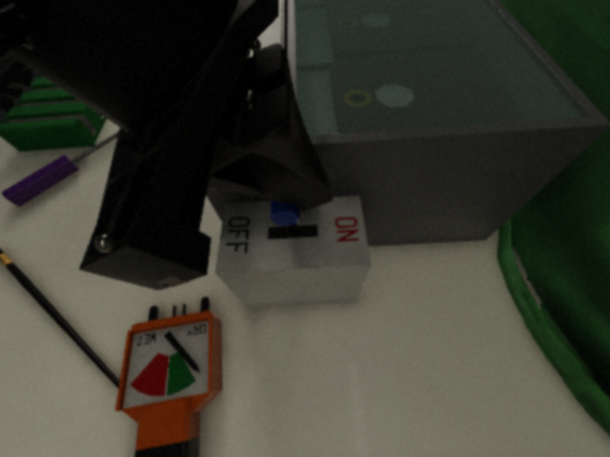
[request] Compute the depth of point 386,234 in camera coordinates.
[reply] about 0.266 metres
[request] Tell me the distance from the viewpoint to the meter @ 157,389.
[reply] about 0.211 metres
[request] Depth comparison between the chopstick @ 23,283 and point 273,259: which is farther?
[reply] the chopstick @ 23,283
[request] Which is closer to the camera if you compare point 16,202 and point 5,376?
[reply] point 5,376
